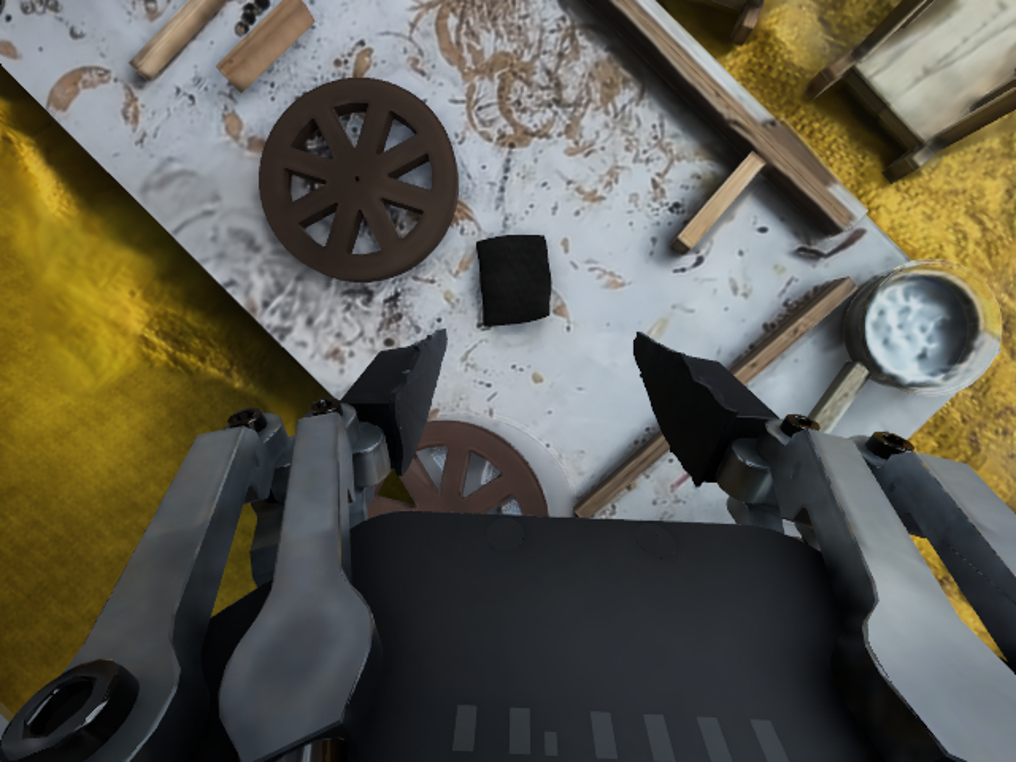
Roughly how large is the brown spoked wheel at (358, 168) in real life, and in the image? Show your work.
True span: about 13.1 cm
Opposite edges: (358, 78), (358, 282)
Span in pixels = 282 - 78 = 204 px
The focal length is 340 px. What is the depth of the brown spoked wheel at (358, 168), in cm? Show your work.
Distance from the camera = focal length * true span / span in pixels = 340 * 13.1 / 204 = 21.8 cm
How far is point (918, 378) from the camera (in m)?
0.215
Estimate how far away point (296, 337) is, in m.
0.231
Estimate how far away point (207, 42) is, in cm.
23.3
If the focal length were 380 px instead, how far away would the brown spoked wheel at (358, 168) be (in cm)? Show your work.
Distance from the camera = focal length * true span / span in pixels = 380 * 13.1 / 204 = 24.4 cm
